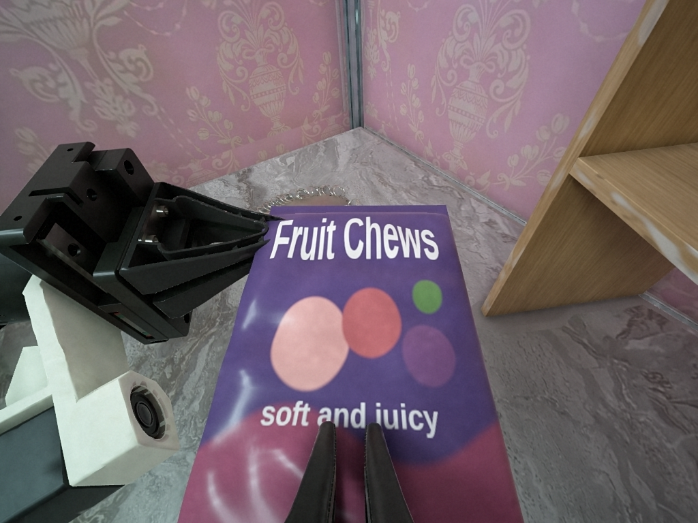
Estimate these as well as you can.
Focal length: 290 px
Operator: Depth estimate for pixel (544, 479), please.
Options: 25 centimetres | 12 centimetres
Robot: 25 centimetres
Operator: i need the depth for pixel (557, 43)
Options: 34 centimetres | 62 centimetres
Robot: 34 centimetres
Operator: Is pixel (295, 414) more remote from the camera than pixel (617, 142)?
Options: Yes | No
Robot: No
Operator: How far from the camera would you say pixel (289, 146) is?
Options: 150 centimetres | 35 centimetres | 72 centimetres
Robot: 72 centimetres
